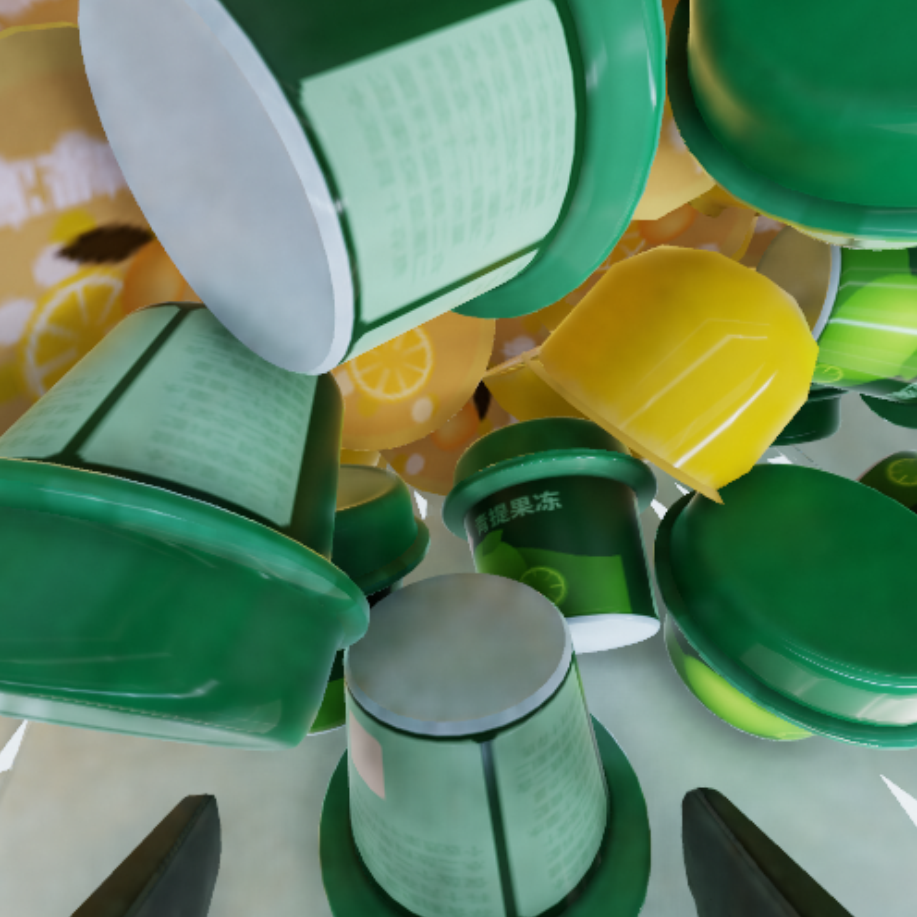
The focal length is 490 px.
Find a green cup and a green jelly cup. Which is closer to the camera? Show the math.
Green cup: at (448, 723), depth: about 6.8 cm
Green jelly cup: at (496, 37), depth: about 4.2 cm
Depths: 4.2 < 6.8
Closer to the camera: green jelly cup
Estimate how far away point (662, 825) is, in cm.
10.8
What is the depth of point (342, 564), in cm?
9.8
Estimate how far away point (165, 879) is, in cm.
6.5
